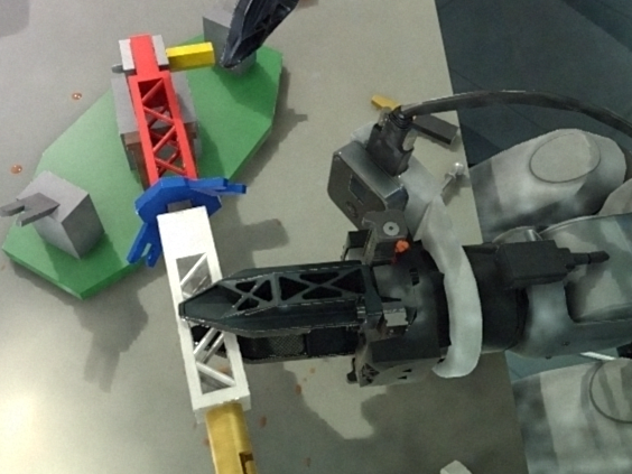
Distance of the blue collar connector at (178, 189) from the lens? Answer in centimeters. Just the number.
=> 26.0
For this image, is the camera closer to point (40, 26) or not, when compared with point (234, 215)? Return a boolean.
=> false
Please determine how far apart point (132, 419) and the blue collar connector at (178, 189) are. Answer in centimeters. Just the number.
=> 12.4
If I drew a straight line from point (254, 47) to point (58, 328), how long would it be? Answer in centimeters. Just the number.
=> 18.7
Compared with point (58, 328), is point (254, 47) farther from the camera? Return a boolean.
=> false
